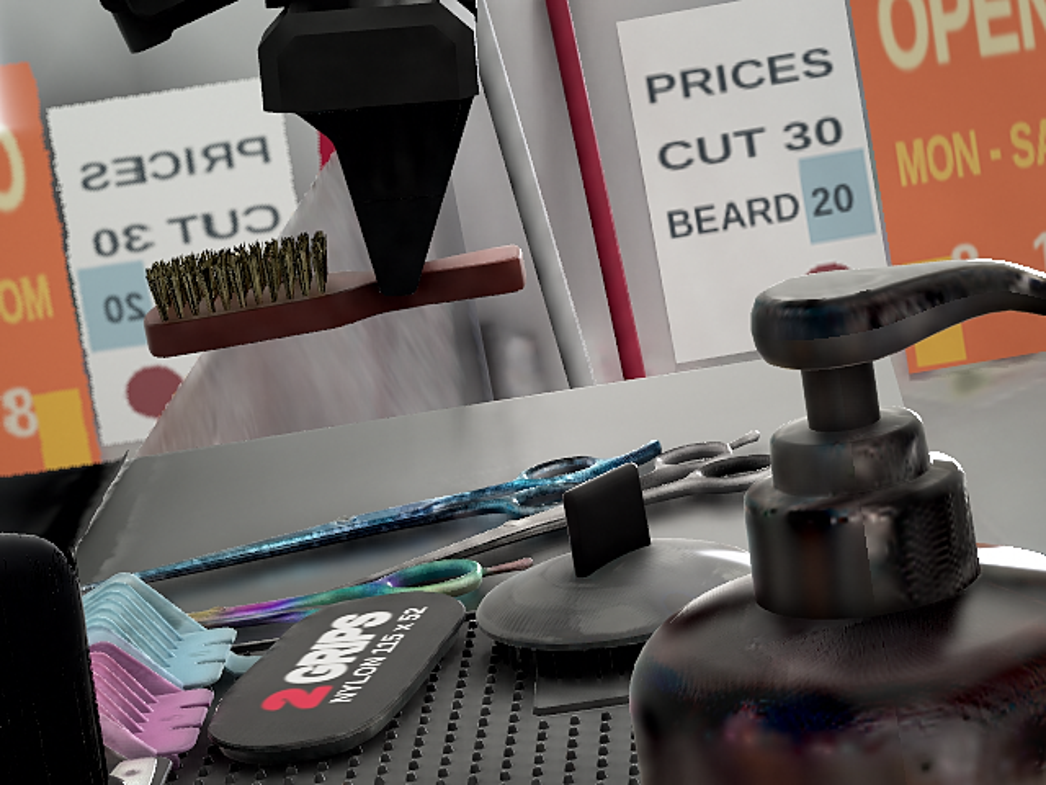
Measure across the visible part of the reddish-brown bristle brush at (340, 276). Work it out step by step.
Real size ≈ 11.8 cm
Opposite edges: (150, 310), (517, 246)
Apparent size = √((517 - 150)² + (310 - 246)²) = 373 px
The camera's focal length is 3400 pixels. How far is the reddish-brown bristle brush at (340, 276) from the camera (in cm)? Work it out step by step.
Distance from the camera = focal length × real size / apparent size = 3400 × 11.8 / 373 = 107.6 cm
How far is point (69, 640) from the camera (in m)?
0.63
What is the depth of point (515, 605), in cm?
90.6
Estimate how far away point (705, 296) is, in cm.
272.6
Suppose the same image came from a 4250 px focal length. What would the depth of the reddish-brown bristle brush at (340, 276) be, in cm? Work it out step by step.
Distance from the camera = focal length × real size / apparent size = 4250 × 11.8 / 373 = 134.5 cm
